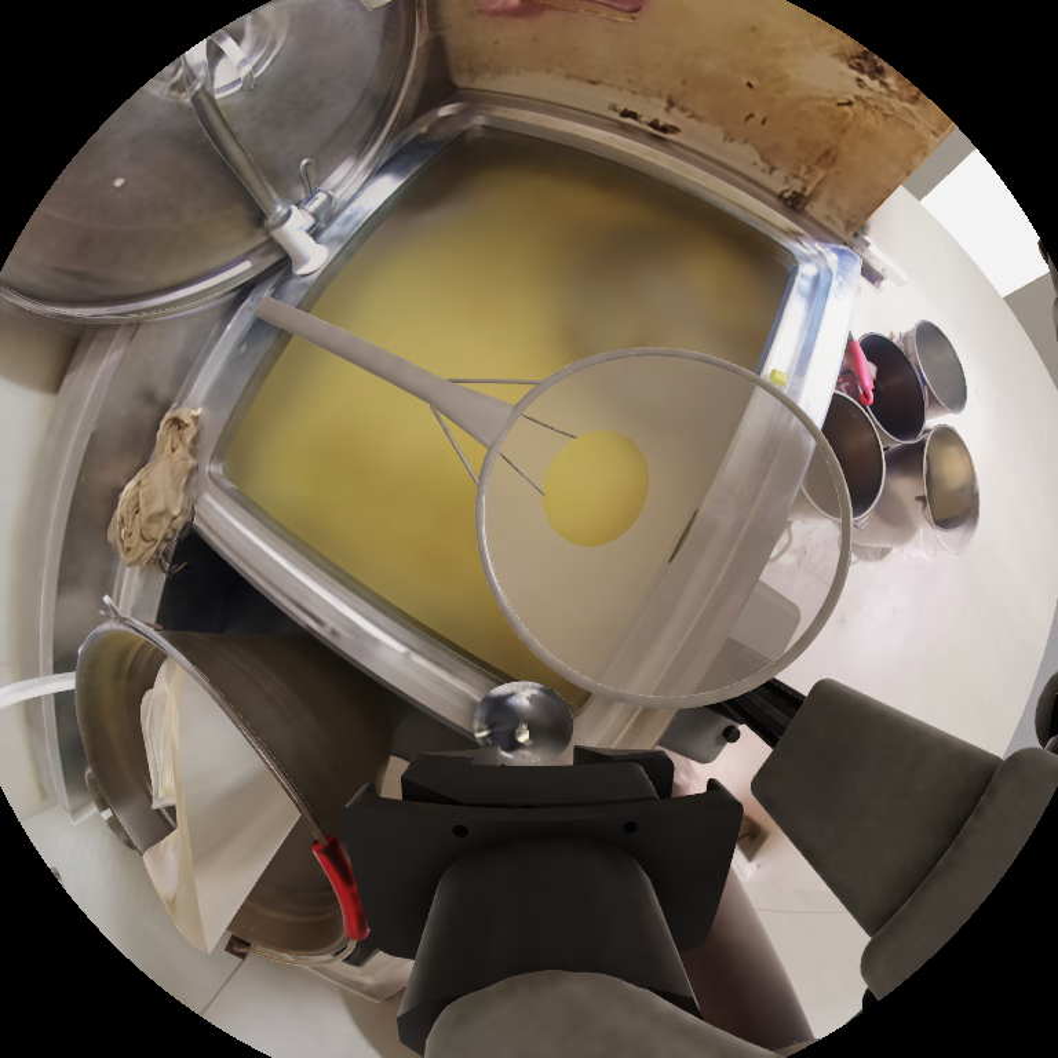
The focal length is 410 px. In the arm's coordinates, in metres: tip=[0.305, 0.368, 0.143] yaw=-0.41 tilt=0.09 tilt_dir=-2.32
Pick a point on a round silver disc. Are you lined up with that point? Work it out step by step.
Round silver disc: at (529, 726)
Going straight down, the gripper lands at: (538, 684)
Error right in the picture ≈ -0.007 m
Error up in the picture ≈ -0.039 m
Picture right, in the arm's axes = (cos(yaw), sin(yaw)) = (cos(-0.41), sin(-0.41)) = (0.917, -0.399)
Picture up, in the arm's axes = (-sin(yaw), cos(yaw)) = (0.399, 0.917)
Move = error right * picture right + error up * picture up = -0.007 * (0.917, -0.399) + (-0.039) * (0.399, 0.917) = (-0.022, -0.033) m
New position = tip + move = (0.305, 0.368) + (-0.022, -0.033) = (0.283, 0.335) m
Distance to move = sqrt((-0.022)^2 + (-0.033)^2) = 0.040 m
Lined up (within 0.02 m)? 0.040 >= 0.02, so no
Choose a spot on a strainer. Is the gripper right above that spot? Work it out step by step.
Strainer: at (781, 593)
Going straight down, the gripper lands at: (538, 684)
Error right in the picture ≈ 0.159 m
Error up in the picture ≈ 0.070 m
Picture right, in the arm's axes = (cos(yaw), sin(yaw)) = (cos(-0.41), sin(-0.41)) = (0.917, -0.399)
Picture up, in the arm's axes = (-sin(yaw), cos(yaw)) = (0.399, 0.917)
Move = error right * picture right + error up * picture up = 0.159 * (0.917, -0.399) + 0.070 * (0.399, 0.917) = (0.174, 0.001) m
New position = tip + move = (0.305, 0.368) + (0.174, 0.001) = (0.479, 0.369) m
Distance to move = sqrt(0.174^2 + 0.001^2) = 0.174 m
Lined up (within 0.02 m)? 0.174 >= 0.02, so no
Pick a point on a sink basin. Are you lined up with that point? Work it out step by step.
Sink basin: at (314, 295)
Going straight down, the gripper lands at: (538, 684)
Error right in the picture ≈ -0.220 m
Error up in the picture ≈ 0.344 m
Picture right, in the arm's axes = (cos(yaw), sin(yaw)) = (cos(-0.41), sin(-0.41)) = (0.917, -0.399)
Picture up, in the arm's axes = (-sin(yaw), cos(yaw)) = (0.399, 0.917)
Move = error right * picture right + error up * picture up = -0.220 * (0.917, -0.399) + 0.344 * (0.399, 0.917) = (-0.064, 0.403) m
New position = tip + move = (0.305, 0.368) + (-0.064, 0.403) = (0.241, 0.771) m
Distance to move = sqrt((-0.064)^2 + 0.403^2) = 0.408 m
Lined up (within 0.02 m)? 0.408 >= 0.02, so no
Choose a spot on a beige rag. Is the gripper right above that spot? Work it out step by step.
Beige rag: at (153, 517)
Going straight down, the gripper lands at: (538, 684)
Error right in the picture ≈ -0.363 m
Error up in the picture ≈ 0.122 m
Picture right, in the arm's axes = (cos(yaw), sin(yaw)) = (cos(-0.41), sin(-0.41)) = (0.917, -0.399)
Picture up, in the arm's axes = (-sin(yaw), cos(yaw)) = (0.399, 0.917)
Move = error right * picture right + error up * picture up = -0.363 * (0.917, -0.399) + 0.122 * (0.399, 0.917) = (-0.284, 0.257) m
New position = tip + move = (0.305, 0.368) + (-0.284, 0.257) = (0.021, 0.625) m
Distance to move = sqrt((-0.284)^2 + 0.257^2) = 0.383 m
Lined up (within 0.02 m)? 0.383 >= 0.02, so no
